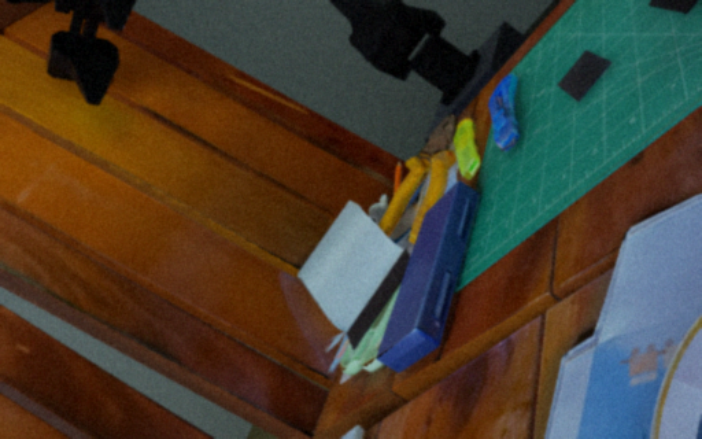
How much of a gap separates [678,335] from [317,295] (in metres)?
0.38

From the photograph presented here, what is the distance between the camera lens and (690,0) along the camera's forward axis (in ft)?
1.09

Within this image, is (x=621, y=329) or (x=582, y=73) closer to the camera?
(x=621, y=329)

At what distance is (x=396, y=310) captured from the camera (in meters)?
0.42

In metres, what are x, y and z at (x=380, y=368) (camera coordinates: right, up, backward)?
(0.021, -0.107, -0.431)

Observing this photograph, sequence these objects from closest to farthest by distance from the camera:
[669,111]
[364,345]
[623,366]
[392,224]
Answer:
[623,366], [669,111], [364,345], [392,224]

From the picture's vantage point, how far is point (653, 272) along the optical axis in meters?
0.22

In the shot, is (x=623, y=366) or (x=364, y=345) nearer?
(x=623, y=366)

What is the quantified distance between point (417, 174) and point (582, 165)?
10.28 inches

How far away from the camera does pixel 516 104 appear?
1.715 ft

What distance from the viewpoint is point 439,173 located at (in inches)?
22.20

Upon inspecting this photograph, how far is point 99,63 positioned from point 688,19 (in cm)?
50.0

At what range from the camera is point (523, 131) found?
18.36 inches

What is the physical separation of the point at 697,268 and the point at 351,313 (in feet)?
1.13

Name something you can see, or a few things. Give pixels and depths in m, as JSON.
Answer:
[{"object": "blue utility knife", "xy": [502, 118], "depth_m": 0.475}, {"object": "dark blue pencil case", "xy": [396, 346], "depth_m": 0.380}, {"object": "yellow handled pliers", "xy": [438, 161], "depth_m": 0.580}]

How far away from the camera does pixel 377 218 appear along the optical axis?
64.6cm

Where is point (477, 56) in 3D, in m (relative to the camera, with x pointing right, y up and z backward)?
(0.172, 0.221, -0.814)

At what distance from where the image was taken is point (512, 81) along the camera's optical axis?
0.55m
